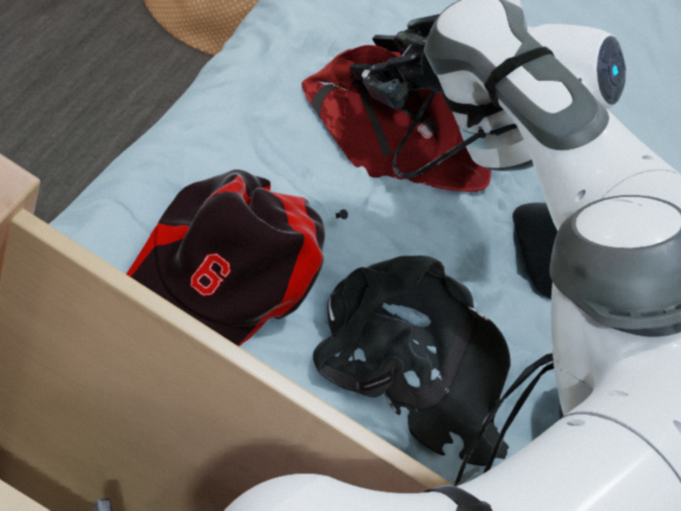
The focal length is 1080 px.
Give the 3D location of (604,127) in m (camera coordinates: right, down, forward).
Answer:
(0.218, -0.106, 0.898)

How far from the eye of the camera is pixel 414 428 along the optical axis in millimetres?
1122

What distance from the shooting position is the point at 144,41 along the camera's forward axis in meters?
2.41

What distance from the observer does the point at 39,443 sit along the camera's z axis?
3.918 ft

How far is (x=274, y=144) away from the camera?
130.2 cm

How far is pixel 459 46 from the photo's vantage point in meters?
1.02

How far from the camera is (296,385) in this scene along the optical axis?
3.021 feet

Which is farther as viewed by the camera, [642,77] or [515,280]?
[642,77]

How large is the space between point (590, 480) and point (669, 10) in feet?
4.29

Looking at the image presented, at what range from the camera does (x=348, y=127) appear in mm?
1343

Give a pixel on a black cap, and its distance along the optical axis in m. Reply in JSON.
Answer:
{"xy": [463, 410], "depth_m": 1.169}

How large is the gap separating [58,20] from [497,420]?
1577 millimetres

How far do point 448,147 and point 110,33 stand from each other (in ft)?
4.09

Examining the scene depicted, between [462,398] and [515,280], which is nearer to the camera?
[462,398]

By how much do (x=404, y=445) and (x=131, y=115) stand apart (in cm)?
137.0

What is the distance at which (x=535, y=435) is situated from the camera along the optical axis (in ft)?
3.92

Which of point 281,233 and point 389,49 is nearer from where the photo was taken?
point 281,233

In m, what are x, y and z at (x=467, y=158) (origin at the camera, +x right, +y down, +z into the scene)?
(0.164, -0.125, 1.396)
